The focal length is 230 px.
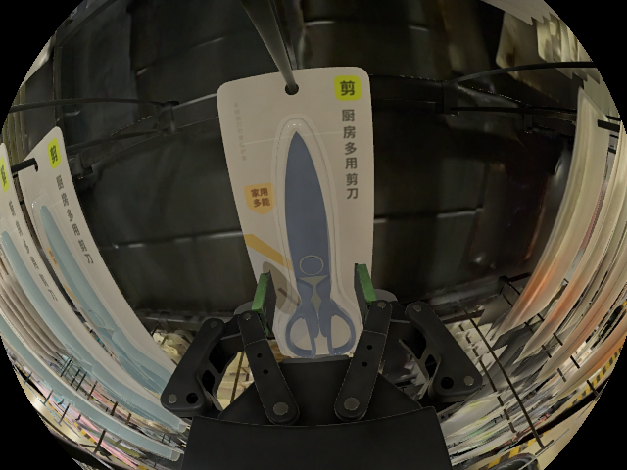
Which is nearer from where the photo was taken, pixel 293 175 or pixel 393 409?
pixel 393 409

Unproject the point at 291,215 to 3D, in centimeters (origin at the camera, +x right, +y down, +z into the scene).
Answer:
(-1.4, -1.2, 14.7)

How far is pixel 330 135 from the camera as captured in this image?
0.426 ft

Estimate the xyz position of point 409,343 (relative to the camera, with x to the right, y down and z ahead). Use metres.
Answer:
(0.054, 0.061, 0.110)

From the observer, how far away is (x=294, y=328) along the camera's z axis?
8.31 inches

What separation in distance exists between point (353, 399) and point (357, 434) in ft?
0.145

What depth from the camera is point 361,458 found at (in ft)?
0.078

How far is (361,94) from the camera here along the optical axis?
11.7cm

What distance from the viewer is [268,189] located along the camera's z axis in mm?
145

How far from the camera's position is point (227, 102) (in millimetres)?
117

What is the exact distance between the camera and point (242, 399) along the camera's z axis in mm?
73

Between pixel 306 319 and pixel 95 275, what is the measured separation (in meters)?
0.172

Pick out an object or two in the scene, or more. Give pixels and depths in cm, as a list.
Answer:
- light blue scissors packet (148,405): 10.6 cm
- hanging card packets (559,243): 8.1 cm

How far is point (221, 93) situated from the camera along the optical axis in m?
0.114

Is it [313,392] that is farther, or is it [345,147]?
[345,147]

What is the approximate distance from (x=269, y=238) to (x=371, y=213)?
0.075 meters

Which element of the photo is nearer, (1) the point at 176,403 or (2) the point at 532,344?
(1) the point at 176,403

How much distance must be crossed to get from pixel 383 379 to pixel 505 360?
0.521 m
